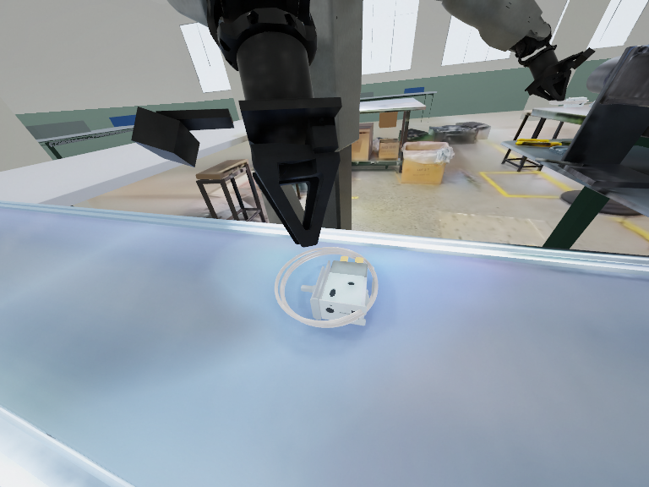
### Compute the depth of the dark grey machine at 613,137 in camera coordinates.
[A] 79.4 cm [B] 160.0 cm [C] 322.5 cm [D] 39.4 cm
[D]

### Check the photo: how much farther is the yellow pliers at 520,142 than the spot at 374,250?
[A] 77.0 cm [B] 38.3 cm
[B]

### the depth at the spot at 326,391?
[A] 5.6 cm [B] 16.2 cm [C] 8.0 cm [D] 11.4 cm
[D]

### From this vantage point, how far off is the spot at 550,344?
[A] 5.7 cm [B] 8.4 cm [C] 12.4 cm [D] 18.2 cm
[C]

